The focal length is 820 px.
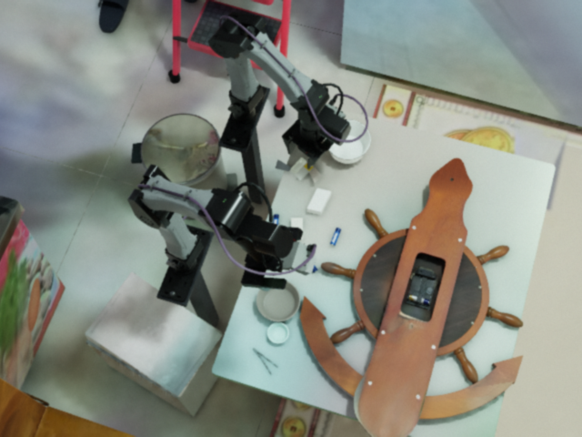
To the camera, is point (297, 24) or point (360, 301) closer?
point (360, 301)

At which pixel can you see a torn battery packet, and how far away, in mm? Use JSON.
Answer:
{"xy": [301, 170], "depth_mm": 2225}

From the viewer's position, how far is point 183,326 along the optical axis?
2292 mm

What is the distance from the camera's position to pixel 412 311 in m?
2.036

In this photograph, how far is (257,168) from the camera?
2.566 m

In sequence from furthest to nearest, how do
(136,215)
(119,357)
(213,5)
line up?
(213,5)
(119,357)
(136,215)

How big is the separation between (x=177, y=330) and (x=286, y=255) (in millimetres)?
786

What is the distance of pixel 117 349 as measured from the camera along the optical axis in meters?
2.273

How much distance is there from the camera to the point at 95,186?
2844 mm

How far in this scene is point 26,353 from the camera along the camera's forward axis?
2477 mm

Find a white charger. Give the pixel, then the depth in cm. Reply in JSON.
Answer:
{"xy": [319, 207], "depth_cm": 215.9}

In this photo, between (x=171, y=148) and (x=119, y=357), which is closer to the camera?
(x=119, y=357)

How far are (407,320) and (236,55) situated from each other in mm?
756

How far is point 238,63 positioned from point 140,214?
1.591ft

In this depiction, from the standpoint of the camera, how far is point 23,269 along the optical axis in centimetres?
222.8

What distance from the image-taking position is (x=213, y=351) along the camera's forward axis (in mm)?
2361

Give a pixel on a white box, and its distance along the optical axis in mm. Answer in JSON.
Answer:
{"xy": [175, 360], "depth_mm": 2254}

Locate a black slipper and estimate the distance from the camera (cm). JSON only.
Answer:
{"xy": [107, 25], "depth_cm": 307.8}

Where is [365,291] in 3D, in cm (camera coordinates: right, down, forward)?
(18.6, 18.3, 206.1)

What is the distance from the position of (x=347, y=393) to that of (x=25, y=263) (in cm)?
94.3

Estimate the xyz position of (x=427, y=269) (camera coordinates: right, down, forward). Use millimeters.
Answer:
(341, 128, 2049)
